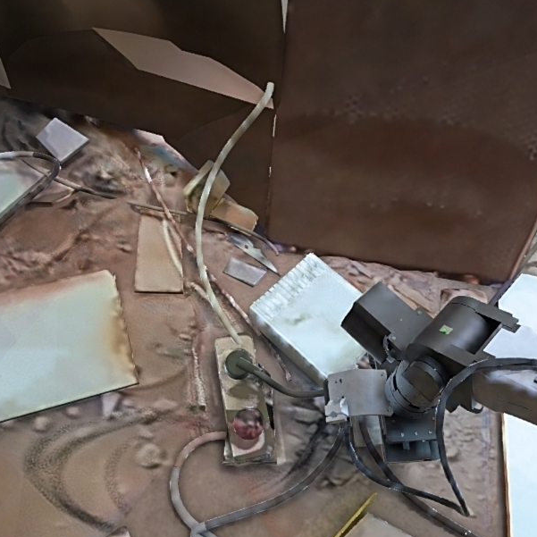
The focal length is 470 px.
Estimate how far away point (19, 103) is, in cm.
87.7
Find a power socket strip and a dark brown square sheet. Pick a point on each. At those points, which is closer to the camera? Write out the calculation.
Power socket strip: pixel (239, 400), depth ≈ 59.2 cm
Dark brown square sheet: pixel (429, 169), depth ≈ 65.8 cm
Comparison: 59.2 < 65.8
Closer: power socket strip
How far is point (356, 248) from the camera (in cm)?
74.2
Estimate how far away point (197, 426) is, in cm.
60.9
